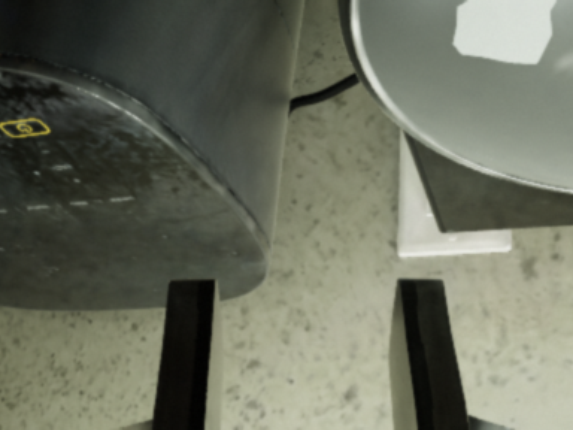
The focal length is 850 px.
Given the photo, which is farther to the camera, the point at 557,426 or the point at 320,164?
the point at 320,164

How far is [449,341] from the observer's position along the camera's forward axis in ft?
0.40

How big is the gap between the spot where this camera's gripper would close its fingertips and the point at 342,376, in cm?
39.3

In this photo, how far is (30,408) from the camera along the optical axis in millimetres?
586

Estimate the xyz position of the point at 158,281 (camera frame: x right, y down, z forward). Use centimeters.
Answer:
(-7.7, 4.0, 51.4)

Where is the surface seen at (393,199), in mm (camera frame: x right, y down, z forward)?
(71, -10, 565)

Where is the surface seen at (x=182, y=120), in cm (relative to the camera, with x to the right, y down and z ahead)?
(-4.6, -4.2, 38.2)

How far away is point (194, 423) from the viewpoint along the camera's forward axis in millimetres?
112

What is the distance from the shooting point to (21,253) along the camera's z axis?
0.50 metres

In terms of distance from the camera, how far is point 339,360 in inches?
20.79

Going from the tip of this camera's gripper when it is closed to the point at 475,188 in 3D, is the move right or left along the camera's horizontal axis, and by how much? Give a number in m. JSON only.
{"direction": "right", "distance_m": 0.090}

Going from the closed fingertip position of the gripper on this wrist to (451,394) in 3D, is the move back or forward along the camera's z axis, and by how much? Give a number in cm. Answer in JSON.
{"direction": "back", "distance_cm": 2.4}

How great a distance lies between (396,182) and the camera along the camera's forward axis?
1.867 feet

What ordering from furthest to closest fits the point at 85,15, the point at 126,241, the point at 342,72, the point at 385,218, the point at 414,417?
the point at 342,72
the point at 385,218
the point at 126,241
the point at 85,15
the point at 414,417

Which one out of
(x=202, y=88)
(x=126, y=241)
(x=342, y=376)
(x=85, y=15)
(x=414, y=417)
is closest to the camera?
(x=414, y=417)

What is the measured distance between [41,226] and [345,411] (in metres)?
0.21

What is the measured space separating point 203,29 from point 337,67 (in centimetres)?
23.5

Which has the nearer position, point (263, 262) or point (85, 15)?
point (85, 15)

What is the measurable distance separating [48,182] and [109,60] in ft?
0.30

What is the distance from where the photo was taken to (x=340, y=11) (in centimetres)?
29.1

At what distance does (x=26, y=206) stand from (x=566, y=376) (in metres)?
0.31

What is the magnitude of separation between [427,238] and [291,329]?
104 mm

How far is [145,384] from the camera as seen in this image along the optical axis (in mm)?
565

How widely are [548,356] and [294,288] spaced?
165mm

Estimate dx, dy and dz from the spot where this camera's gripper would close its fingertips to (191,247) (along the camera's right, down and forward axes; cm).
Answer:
(-5.5, 0.1, 32.6)

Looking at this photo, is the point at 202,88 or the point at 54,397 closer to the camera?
the point at 202,88

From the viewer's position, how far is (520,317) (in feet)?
1.65
